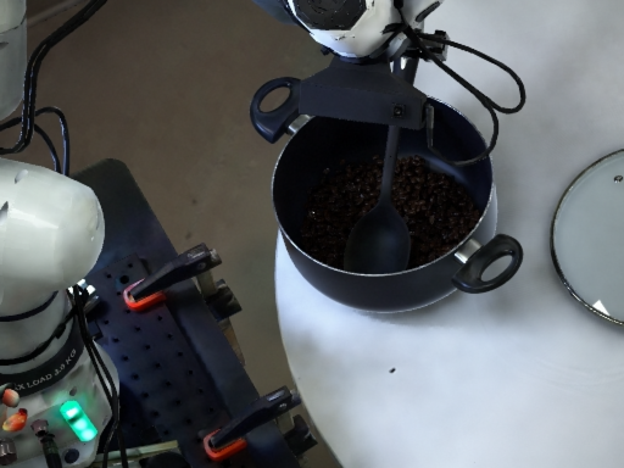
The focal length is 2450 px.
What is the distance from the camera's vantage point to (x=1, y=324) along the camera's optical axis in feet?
7.369

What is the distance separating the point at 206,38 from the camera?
387.6 centimetres

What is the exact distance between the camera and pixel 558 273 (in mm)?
2678

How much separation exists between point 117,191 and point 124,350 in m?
0.209

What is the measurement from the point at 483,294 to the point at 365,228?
0.151 meters

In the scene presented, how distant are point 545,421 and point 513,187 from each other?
30.3cm

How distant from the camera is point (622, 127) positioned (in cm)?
278.6

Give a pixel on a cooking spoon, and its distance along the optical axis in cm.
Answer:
[377, 237], 272.5 cm

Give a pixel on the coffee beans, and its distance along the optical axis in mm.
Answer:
[458, 213], 2740 mm

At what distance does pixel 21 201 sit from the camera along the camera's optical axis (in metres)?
2.127

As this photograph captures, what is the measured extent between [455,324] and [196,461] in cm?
37.4

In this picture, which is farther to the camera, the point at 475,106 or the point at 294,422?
the point at 475,106

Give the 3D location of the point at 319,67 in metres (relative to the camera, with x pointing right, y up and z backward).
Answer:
(0.012, 0.259, -3.812)

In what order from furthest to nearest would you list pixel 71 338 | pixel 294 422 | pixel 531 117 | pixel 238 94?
pixel 238 94 → pixel 531 117 → pixel 294 422 → pixel 71 338

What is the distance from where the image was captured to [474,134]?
2.695 metres

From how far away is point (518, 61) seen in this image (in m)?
2.857

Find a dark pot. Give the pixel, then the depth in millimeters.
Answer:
(302, 168), 2764 millimeters

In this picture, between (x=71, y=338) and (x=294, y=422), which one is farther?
(x=294, y=422)

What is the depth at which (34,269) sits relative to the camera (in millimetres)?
2135

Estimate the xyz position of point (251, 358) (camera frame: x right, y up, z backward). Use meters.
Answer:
(-0.087, -0.181, -3.541)
